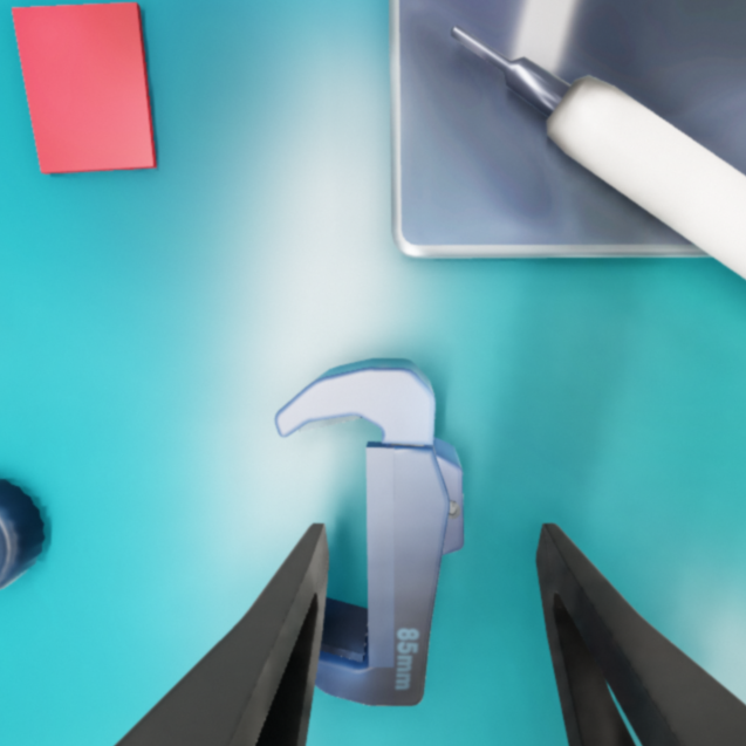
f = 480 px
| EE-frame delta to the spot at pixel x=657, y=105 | right: 0.054 meters, up: 0.091 meters and forward: 0.054 meters |
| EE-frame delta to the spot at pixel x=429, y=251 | left: 0.001 meters, up: 0.060 meters and forward: 0.039 meters |
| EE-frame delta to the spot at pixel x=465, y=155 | right: 0.008 meters, up: 0.081 meters and forward: 0.048 meters |
